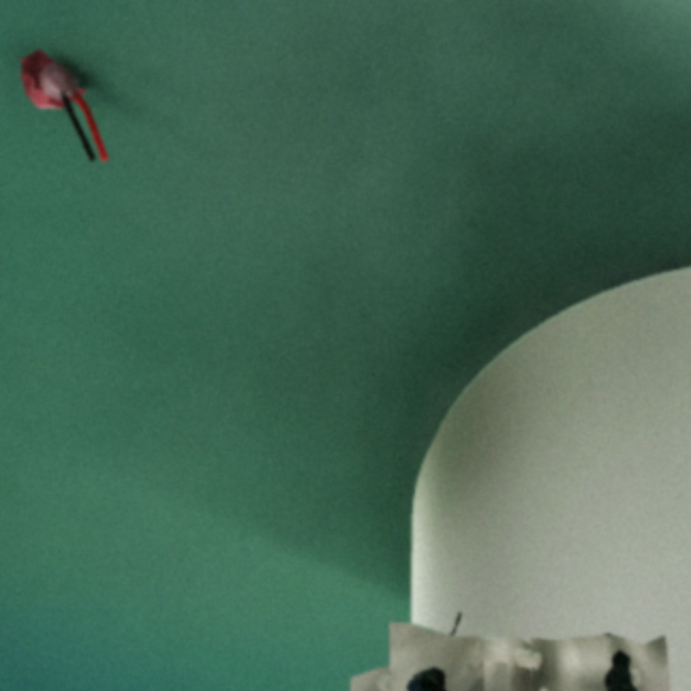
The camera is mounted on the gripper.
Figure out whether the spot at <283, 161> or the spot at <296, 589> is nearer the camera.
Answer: The spot at <283, 161>
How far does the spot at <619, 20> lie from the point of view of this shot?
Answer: 0.15 m
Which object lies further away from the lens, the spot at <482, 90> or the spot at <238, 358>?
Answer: The spot at <238, 358>
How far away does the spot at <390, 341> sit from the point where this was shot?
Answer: 0.19 m
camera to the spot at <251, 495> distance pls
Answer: 0.20 m
